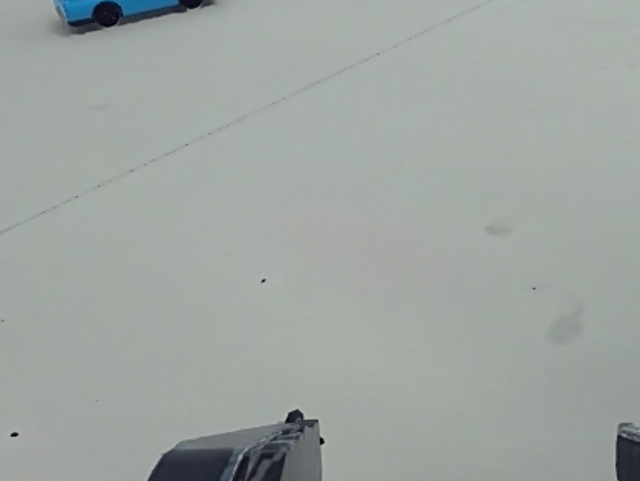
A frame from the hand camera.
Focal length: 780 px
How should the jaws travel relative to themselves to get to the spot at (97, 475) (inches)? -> left 3.2 inches, down 2.2 inches, forward 3.5 inches
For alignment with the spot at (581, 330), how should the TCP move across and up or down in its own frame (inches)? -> right 1.7 inches, down 1.3 inches
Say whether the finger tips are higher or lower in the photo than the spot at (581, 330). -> lower
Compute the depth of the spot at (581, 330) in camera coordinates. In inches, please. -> 8.8 inches
